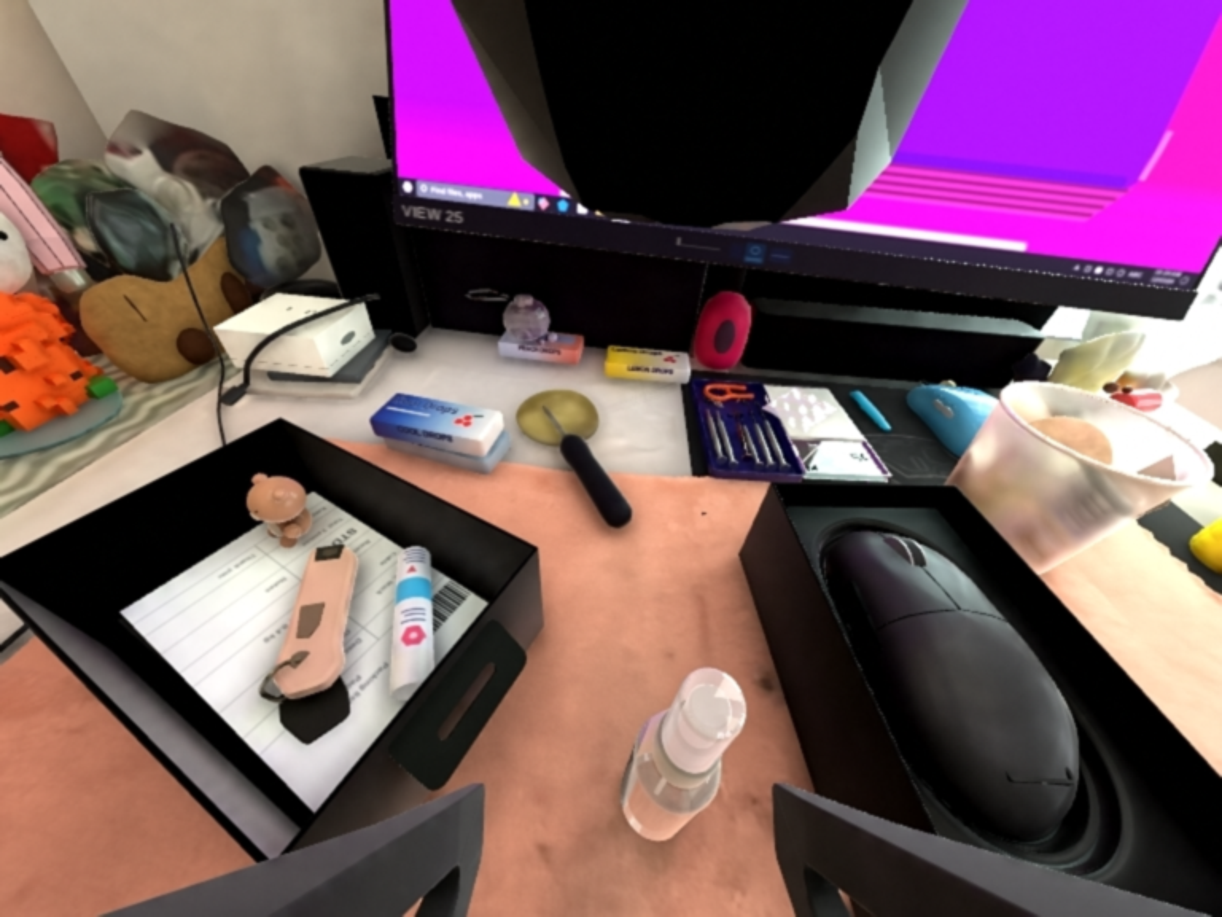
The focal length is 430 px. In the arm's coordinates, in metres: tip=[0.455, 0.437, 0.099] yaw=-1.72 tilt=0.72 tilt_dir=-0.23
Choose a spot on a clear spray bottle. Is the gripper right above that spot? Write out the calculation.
Clear spray bottle: pixel (642, 799)
Going straight down, the gripper lands at: (601, 869)
Offset right in the picture ≈ 0.011 m
Offset up in the picture ≈ 0.014 m
Picture right, in the arm's axes = (cos(yaw), sin(yaw)) = (cos(-1.72), sin(-1.72)) = (-0.149, -0.989)
Picture up, in the arm's axes = (-sin(yaw), cos(yaw)) = (0.989, -0.149)
Move = offset right × picture right + offset up × picture up = 0.011 × (-0.149, -0.989) + 0.014 × (0.989, -0.149) = (0.012, -0.013) m
New position = tip + move = (0.455, 0.437) + (0.012, -0.013) = (0.467, 0.424) m
Distance to move = √(0.012² + (-0.013)²) = 0.018 m
Lined up (within 0.02 m)? 0.018 < 0.02, so yes
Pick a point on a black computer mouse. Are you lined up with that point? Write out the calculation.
Black computer mouse: pixel (928, 650)
Going straight down, the gripper lands at: (601, 869)
Offset right in the picture ≈ 0.120 m
Offset up in the picture ≈ 0.055 m
Picture right, in the arm's axes = (cos(yaw), sin(yaw)) = (cos(-1.72), sin(-1.72)) = (-0.149, -0.989)
Picture up, in the arm's axes = (-sin(yaw), cos(yaw)) = (0.989, -0.149)
Move = offset right × picture right + offset up × picture up = 0.120 × (-0.149, -0.989) + 0.055 × (0.989, -0.149) = (0.037, -0.127) m
New position = tip + move = (0.455, 0.437) + (0.037, -0.127) = (0.492, 0.310) m
Distance to move = √(0.037² + (-0.127)²) = 0.132 m
Lined up (within 0.02 m)? 0.132 ≥ 0.02, so no
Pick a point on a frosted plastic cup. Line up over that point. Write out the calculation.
Frosted plastic cup: pixel (1031, 462)
Going straight down, the gripper lands at: (601, 869)
Offset right in the picture ≈ 0.232 m
Offset up in the picture ≈ 0.158 m
Picture right, in the arm's axes = (cos(yaw), sin(yaw)) = (cos(-1.72), sin(-1.72)) = (-0.149, -0.989)
Picture up, in the arm's axes = (-sin(yaw), cos(yaw)) = (0.989, -0.149)
Move = offset right × picture right + offset up × picture up = 0.232 × (-0.149, -0.989) + 0.158 × (0.989, -0.149) = (0.122, -0.253) m
New position = tip + move = (0.455, 0.437) + (0.122, -0.253) = (0.577, 0.184) m
Distance to move = √(0.122² + (-0.253)²) = 0.281 m
Lined up before the move (within 0.02 m)? 0.281 ≥ 0.02, so no
